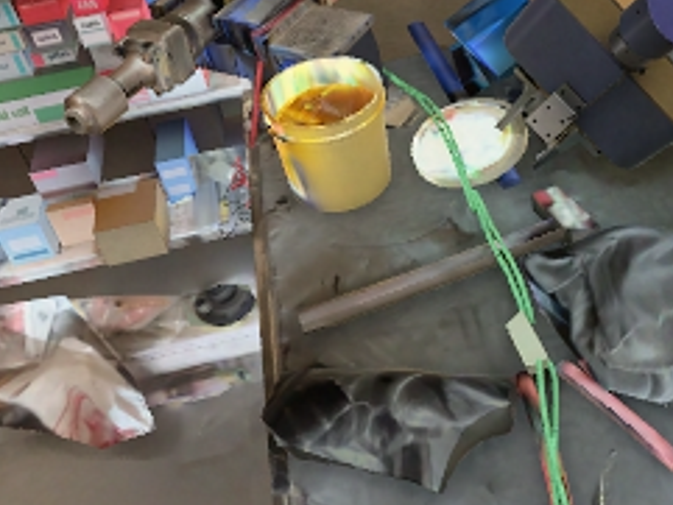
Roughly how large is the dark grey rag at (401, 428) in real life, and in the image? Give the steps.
Physical size ≈ 17.1 cm
Edge pixels: (259, 416), (496, 437)
Size in pixels = √((496 - 259)² + (437 - 416)²) = 238 px
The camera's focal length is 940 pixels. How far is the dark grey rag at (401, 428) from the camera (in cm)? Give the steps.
Depth = focal length × physical size / size in pixels = 940 × 17.1 / 238 = 67.5 cm
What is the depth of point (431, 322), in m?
0.737
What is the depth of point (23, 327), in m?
1.830
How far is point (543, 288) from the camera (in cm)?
74.3
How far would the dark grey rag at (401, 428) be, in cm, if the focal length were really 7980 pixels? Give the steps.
Depth = focal length × physical size / size in pixels = 7980 × 17.1 / 238 = 573.4 cm
